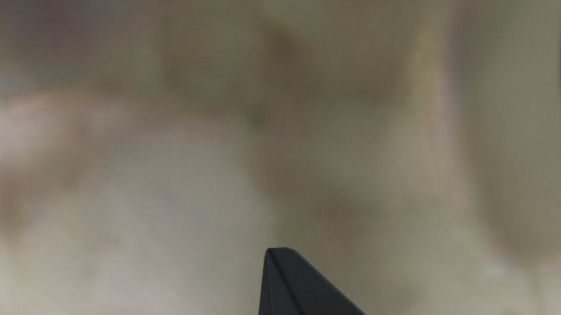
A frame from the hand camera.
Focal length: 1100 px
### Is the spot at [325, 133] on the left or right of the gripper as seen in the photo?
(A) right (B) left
A

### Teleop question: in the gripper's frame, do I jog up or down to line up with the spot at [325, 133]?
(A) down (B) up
A

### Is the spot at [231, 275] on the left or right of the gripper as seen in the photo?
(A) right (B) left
A

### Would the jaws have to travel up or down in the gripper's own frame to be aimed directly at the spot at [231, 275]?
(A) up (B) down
B

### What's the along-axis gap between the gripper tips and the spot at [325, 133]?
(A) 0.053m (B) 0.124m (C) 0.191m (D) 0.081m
D

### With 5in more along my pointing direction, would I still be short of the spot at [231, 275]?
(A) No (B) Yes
A

